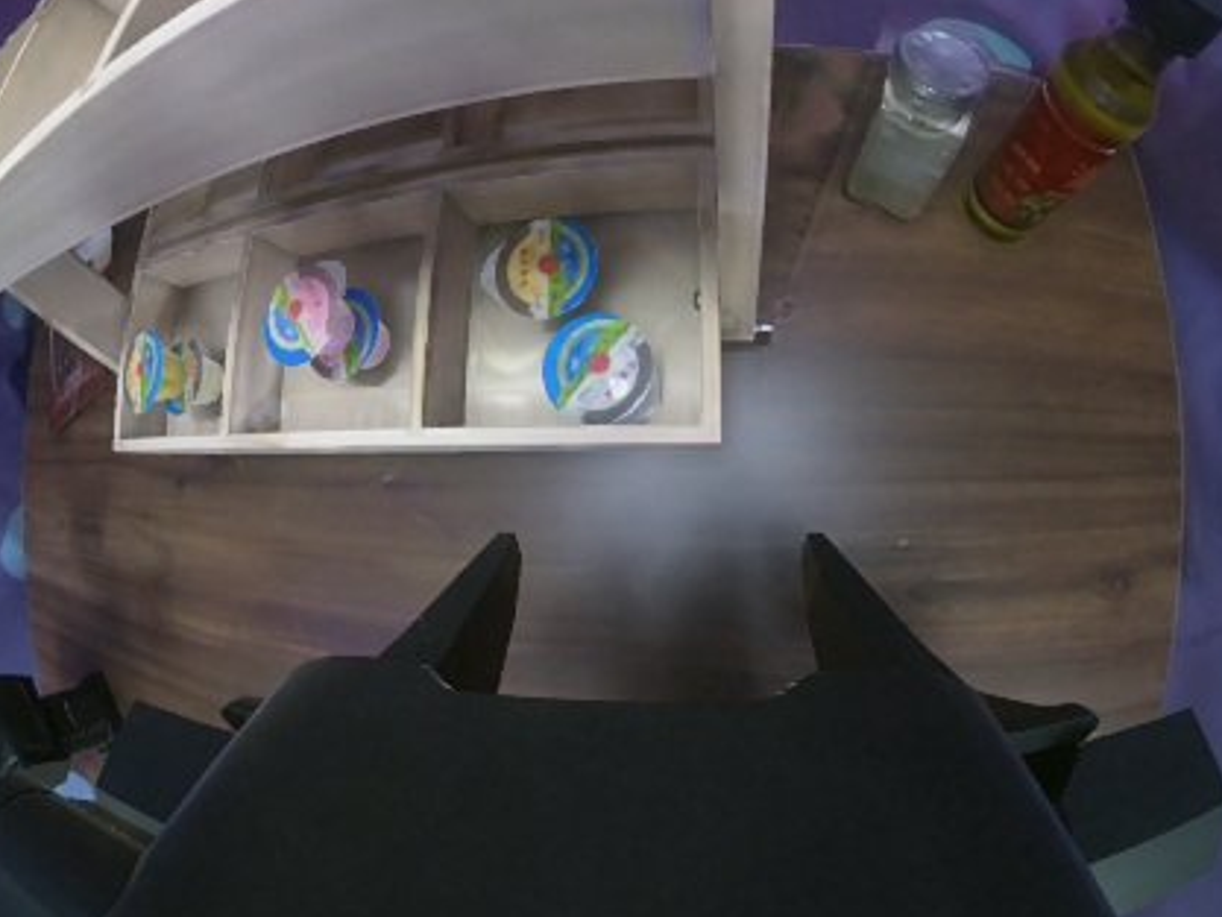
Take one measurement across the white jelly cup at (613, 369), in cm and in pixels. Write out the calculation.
Physical size ≈ 4.9 cm
Edge pixels: (542, 369), (653, 369)
Apparent size = 653 - 542 = 111 px
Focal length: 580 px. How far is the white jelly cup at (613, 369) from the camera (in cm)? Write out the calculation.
Distance from the camera = focal length * physical size / apparent size = 580 * 4.9 / 111 = 25.6 cm
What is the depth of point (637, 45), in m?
0.087
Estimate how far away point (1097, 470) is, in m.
0.260
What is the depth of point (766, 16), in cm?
11.0
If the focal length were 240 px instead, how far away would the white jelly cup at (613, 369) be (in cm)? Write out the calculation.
Distance from the camera = focal length * physical size / apparent size = 240 * 4.9 / 111 = 10.6 cm
